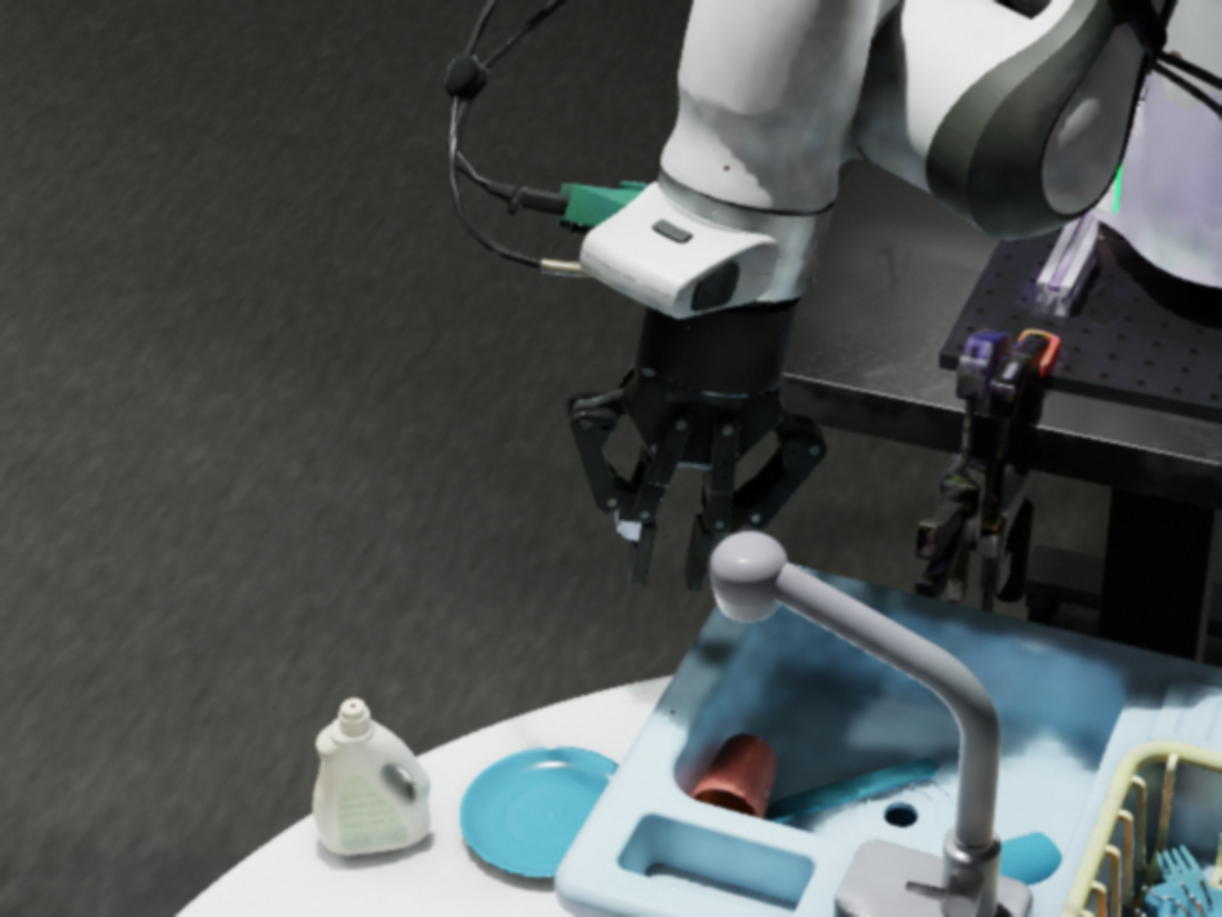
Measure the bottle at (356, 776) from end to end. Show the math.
Physical size: about 6.0 cm
Endpoints: (316, 776), (429, 776)
Apparent size = 429 - 316 = 113 px
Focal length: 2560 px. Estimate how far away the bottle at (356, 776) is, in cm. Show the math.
Distance from the camera = focal length * physical size / apparent size = 2560 * 6.0 / 113 = 135.9 cm
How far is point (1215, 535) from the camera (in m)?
1.882
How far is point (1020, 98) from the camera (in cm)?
117.1
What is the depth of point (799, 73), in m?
1.179
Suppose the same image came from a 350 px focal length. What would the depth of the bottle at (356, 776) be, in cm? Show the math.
Distance from the camera = focal length * physical size / apparent size = 350 * 6.0 / 113 = 18.6 cm
